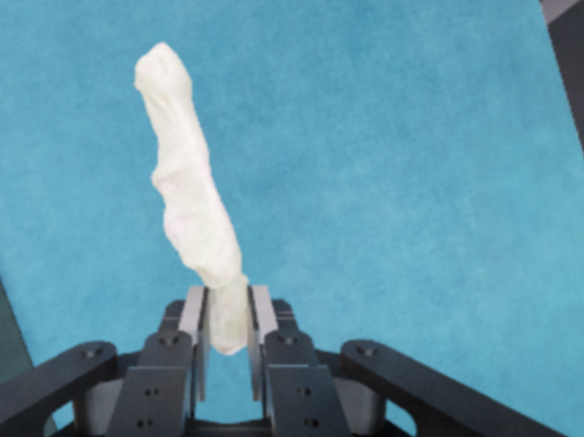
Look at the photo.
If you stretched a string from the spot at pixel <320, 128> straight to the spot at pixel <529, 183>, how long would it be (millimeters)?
119 mm

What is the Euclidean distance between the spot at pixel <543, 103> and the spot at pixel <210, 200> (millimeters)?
220 mm

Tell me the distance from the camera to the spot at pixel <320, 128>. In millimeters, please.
262 mm

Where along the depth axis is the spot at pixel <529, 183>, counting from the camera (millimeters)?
276 mm

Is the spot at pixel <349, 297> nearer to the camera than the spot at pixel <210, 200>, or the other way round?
The spot at pixel <210, 200>

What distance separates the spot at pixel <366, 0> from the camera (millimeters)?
275 mm

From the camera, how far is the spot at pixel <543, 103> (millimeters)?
283 mm

